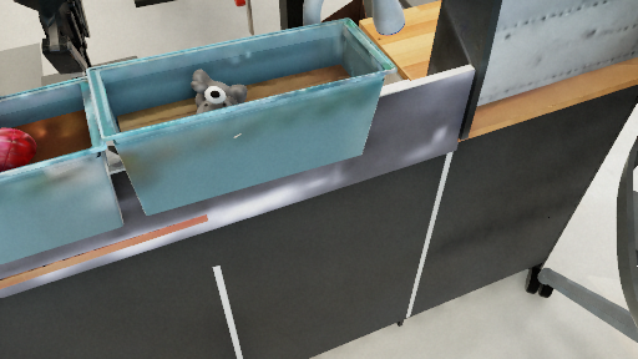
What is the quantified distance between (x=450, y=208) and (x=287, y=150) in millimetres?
392

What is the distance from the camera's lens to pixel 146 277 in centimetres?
64.6

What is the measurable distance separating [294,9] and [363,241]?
0.518 m

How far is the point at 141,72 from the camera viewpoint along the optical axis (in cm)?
49.2

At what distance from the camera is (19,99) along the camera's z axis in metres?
0.468

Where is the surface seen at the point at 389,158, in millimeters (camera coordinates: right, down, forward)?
(87, -25, 654)

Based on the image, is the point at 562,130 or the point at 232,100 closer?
the point at 232,100

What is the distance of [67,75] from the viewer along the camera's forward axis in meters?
1.624

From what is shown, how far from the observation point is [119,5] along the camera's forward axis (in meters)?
1.988

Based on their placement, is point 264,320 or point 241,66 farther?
point 264,320

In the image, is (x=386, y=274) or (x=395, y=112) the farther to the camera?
(x=386, y=274)

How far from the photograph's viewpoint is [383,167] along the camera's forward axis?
662 millimetres

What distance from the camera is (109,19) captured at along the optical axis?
192.5 centimetres

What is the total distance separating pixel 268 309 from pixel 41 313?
1.056 feet

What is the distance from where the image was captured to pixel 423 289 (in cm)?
100.5

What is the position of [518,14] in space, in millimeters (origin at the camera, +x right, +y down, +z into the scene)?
(232, -191, 617)

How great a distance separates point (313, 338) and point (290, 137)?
1.821ft
